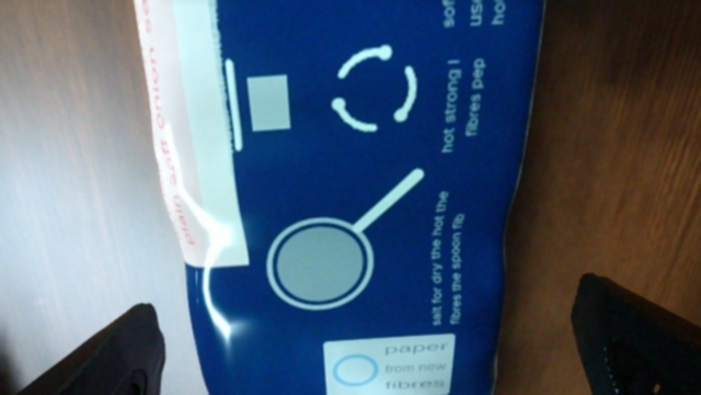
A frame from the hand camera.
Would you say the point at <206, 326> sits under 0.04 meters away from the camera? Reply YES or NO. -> NO.
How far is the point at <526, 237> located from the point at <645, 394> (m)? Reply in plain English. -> Straight-line distance, the point at <526, 237> to the point at <645, 394>: 0.08 meters.
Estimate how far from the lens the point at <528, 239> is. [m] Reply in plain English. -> The range from the camera to the point at <528, 239> is 0.15 meters.
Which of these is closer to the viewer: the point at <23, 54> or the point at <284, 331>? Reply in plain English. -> In the comparison between the point at <23, 54> and the point at <284, 331>, the closer to the camera is the point at <284, 331>.
